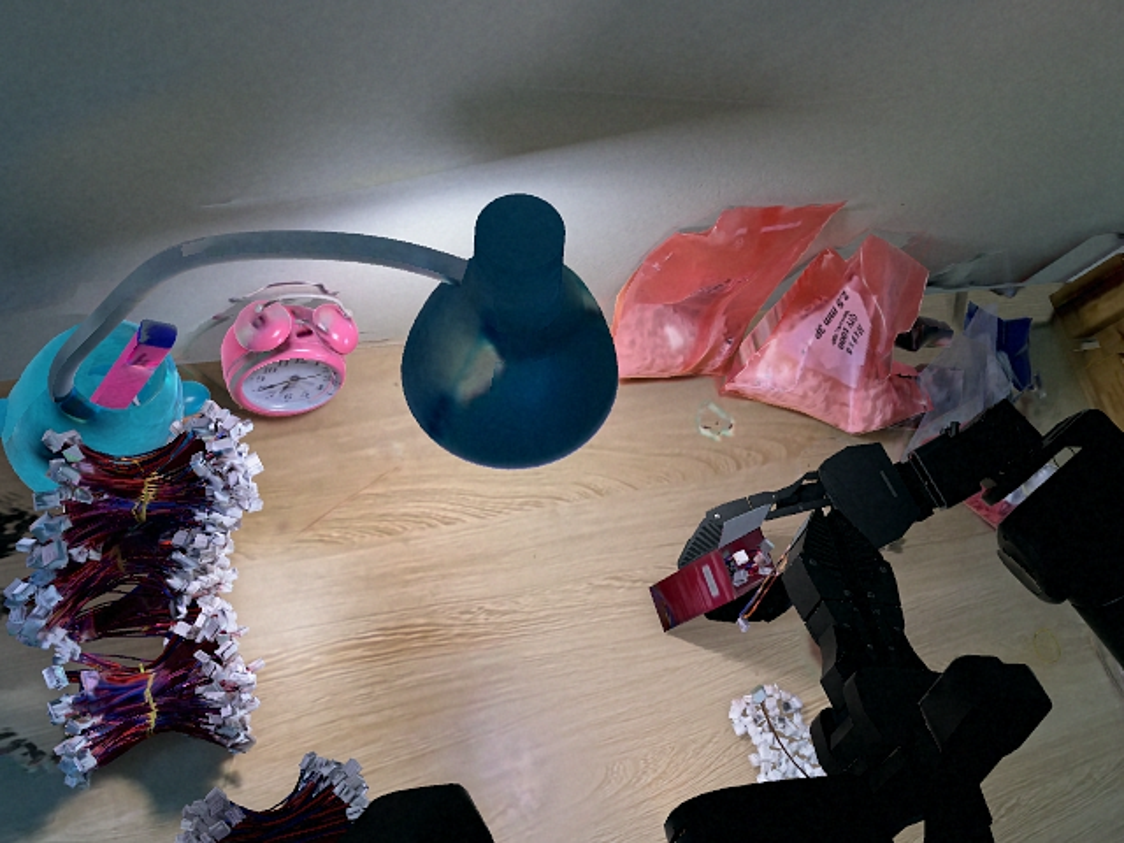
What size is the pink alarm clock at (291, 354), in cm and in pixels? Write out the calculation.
True size ~ 8.8 cm
Endpoints: (221, 354), (345, 354)
Size in the image = 345 - 221 = 124 px
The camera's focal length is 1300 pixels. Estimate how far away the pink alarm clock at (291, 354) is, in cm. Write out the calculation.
Distance from the camera = focal length * true size / size in the image = 1300 * 8.8 / 124 = 92.3 cm
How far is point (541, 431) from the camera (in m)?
0.70
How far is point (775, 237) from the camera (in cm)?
104.4
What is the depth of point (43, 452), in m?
0.84
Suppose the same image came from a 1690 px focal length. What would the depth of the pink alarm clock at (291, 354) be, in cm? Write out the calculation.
Distance from the camera = focal length * true size / size in the image = 1690 * 8.8 / 124 = 119.9 cm
